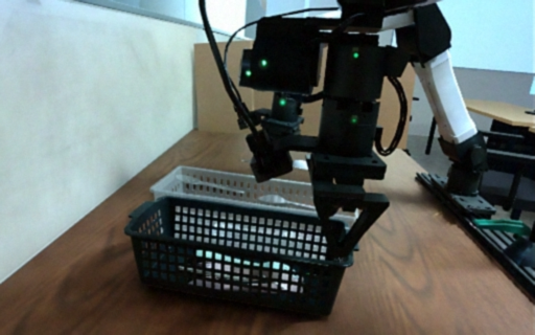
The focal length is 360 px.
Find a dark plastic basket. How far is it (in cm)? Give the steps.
Position in the image: (170, 253)
Edges: (124, 232), (344, 270)
Size in the image = √((344 − 124)² + (270 − 232)²) = 223 px
Actual size ≈ 27.3 cm
Distance from the camera = focal length × actual size ÷ size in the image = 360 × 27.3 ÷ 223 = 44.1 cm
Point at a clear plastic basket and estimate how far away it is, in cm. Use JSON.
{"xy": [163, 186], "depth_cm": 62.4}
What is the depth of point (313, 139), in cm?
38.6
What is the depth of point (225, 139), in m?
1.30
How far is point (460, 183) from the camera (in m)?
0.81
